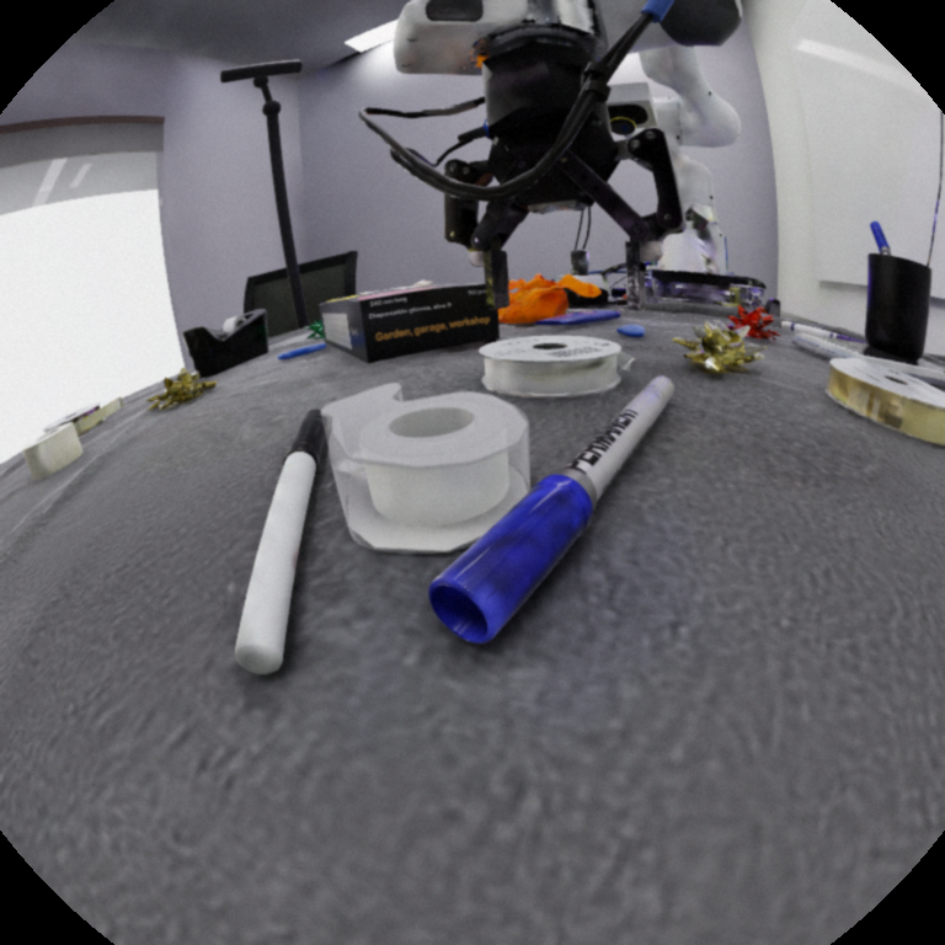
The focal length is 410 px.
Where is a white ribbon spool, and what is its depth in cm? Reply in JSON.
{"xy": [565, 372], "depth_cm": 19.3}
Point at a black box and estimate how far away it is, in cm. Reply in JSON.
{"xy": [400, 331], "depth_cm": 32.9}
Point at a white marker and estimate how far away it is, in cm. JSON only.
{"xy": [276, 559], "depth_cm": 8.2}
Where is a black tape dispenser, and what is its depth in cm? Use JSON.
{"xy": [244, 348], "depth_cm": 47.1}
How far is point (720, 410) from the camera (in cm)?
17.0
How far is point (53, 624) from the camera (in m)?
0.069
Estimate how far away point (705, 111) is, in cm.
44.8
